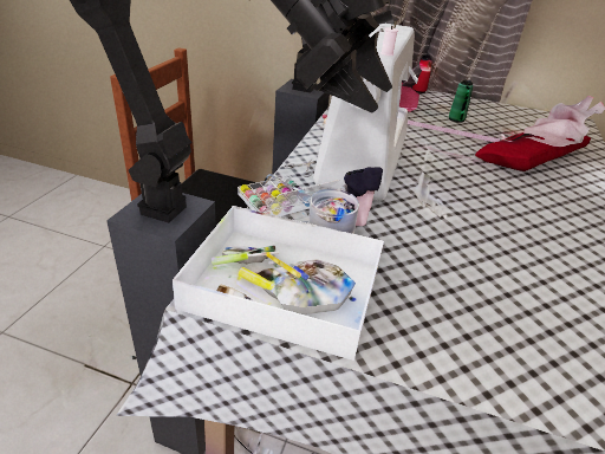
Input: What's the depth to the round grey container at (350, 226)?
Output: ~0.74 metres
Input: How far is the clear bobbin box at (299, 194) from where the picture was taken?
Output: ~0.78 metres
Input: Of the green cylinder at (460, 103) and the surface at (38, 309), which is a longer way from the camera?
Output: The surface at (38, 309)
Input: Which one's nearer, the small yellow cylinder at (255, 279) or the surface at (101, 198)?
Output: The small yellow cylinder at (255, 279)
